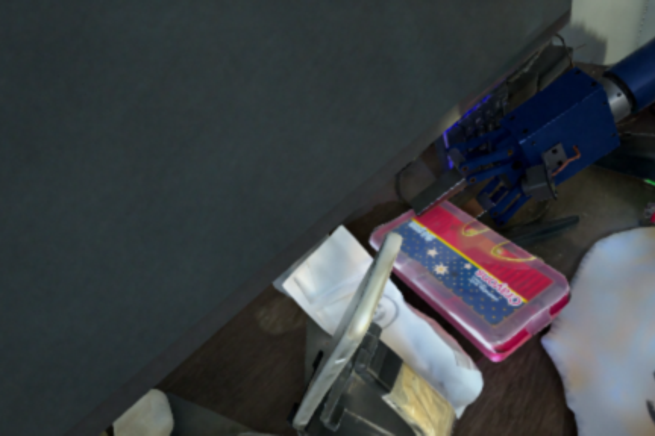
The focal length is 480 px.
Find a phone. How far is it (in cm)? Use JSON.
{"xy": [355, 330], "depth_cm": 23.1}
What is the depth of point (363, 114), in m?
0.32
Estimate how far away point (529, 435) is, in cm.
34.4
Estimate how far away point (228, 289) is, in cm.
27.3
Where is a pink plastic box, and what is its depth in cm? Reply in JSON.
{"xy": [519, 292], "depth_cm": 37.6}
